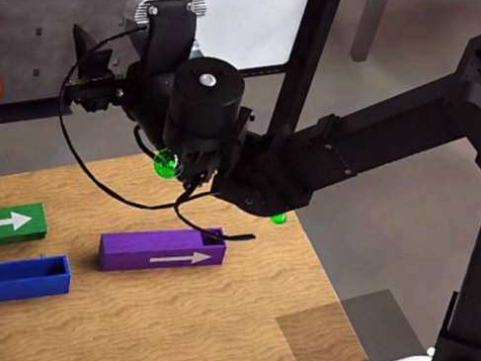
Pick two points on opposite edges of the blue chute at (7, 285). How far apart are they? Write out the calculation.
Real span ≈ 4.2 cm
Edges: (5, 262), (9, 300)
Apparent span = √((9 − 5)² + (300 − 262)²) = 38 px
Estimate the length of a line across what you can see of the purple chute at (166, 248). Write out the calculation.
Real span ≈ 14.3 cm
Edges: (98, 252), (227, 246)
Apparent span = √((227 − 98)² + (252 − 246)²) = 129 px
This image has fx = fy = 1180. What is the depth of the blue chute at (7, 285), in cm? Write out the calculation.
Distance = focal length × real span ÷ apparent span = 1180 × 4.2 ÷ 38 = 130.4 cm
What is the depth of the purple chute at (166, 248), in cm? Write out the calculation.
Distance = focal length × real span ÷ apparent span = 1180 × 14.3 ÷ 129 = 130.8 cm
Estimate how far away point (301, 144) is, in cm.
101.4
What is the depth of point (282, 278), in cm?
134.0
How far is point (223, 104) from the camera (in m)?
1.00
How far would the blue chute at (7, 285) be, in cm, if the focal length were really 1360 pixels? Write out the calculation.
Distance = focal length × real span ÷ apparent span = 1360 × 4.2 ÷ 38 = 150.3 cm
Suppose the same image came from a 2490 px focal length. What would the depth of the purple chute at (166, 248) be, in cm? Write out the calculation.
Distance = focal length × real span ÷ apparent span = 2490 × 14.3 ÷ 129 = 276.0 cm
